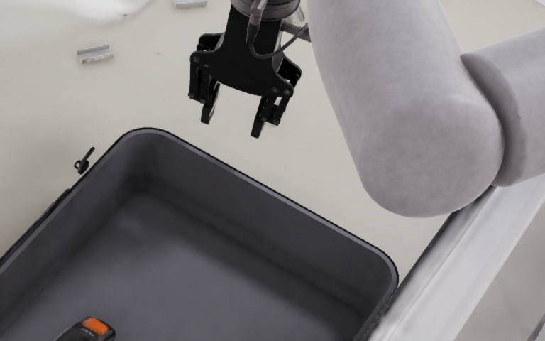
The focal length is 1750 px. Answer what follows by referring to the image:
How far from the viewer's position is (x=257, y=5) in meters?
1.314

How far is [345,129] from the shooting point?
1.032 meters

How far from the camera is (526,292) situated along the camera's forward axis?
5.024 feet

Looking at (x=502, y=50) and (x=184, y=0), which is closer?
(x=502, y=50)

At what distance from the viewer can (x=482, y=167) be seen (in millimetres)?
1007

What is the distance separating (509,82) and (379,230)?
55.4cm

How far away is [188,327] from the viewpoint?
1440mm

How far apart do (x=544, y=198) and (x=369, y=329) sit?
0.257 meters

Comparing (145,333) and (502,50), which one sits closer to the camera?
(502,50)

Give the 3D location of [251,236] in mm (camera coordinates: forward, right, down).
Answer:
(1505, -18, 57)

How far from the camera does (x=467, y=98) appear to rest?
992mm

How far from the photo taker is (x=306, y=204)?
5.103 ft

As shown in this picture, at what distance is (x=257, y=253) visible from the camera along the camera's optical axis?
1.503 m

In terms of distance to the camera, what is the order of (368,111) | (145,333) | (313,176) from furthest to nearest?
1. (313,176)
2. (145,333)
3. (368,111)

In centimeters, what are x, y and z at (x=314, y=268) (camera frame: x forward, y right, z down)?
(149.1, 3.5, 8.4)

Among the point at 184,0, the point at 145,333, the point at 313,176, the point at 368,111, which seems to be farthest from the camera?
the point at 184,0

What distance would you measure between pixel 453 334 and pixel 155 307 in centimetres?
42.0

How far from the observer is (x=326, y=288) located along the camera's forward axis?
4.884ft

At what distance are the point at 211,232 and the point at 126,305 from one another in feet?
0.365

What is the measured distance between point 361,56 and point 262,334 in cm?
46.2

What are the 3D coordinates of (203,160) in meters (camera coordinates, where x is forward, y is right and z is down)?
(1.484, -0.059, -0.008)

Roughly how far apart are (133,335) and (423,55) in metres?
0.495

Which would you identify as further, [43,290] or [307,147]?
[307,147]
